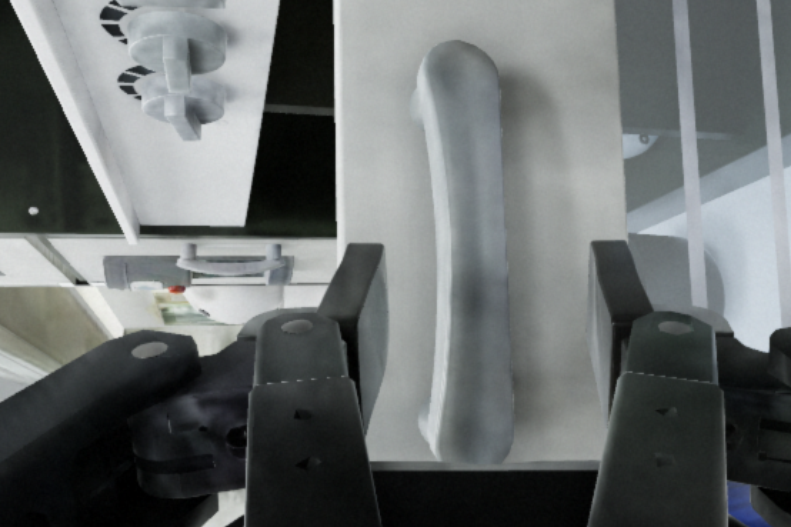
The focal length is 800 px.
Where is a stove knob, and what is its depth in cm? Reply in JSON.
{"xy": [189, 33], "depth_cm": 34.5}
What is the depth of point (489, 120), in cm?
18.4
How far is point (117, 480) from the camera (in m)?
0.112
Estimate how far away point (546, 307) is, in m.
0.213
